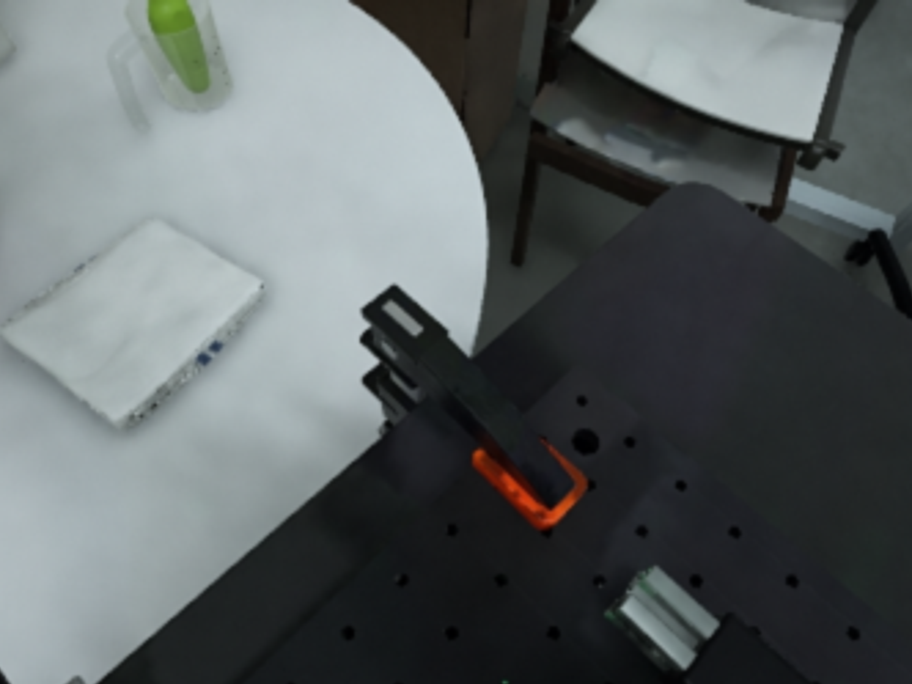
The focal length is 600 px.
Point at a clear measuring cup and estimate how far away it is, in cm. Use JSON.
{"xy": [199, 70], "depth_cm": 59.6}
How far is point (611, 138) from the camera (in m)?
1.054
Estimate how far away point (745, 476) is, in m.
0.254
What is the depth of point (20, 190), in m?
0.584
